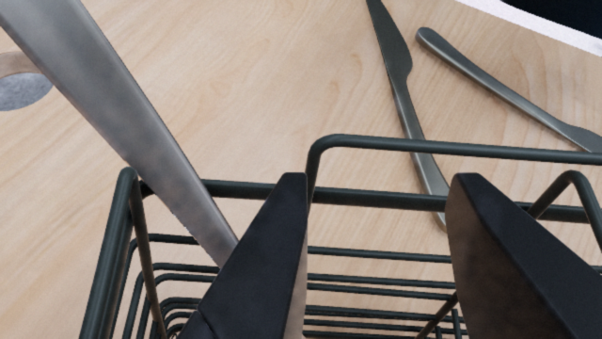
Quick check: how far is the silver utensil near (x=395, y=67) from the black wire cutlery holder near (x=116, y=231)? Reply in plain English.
282 mm
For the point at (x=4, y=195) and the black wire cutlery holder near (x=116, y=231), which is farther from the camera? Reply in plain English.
I'd go with the point at (x=4, y=195).
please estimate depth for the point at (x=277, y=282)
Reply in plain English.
Looks like 62 mm.
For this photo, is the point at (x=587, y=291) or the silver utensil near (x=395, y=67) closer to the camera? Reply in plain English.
That would be the point at (x=587, y=291).
